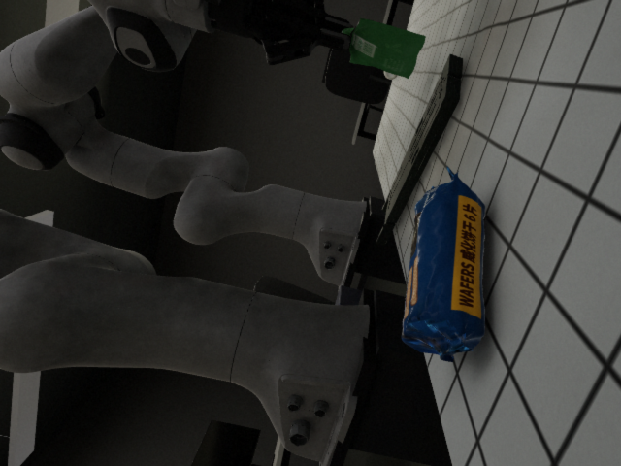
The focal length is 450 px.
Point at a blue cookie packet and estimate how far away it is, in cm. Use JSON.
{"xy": [433, 326], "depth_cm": 20.9}
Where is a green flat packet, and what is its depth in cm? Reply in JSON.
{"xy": [380, 48], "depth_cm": 59.5}
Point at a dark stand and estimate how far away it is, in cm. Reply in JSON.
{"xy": [425, 145], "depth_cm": 44.5}
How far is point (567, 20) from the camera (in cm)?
21.8
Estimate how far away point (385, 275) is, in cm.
100.6
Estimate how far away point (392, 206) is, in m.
0.54
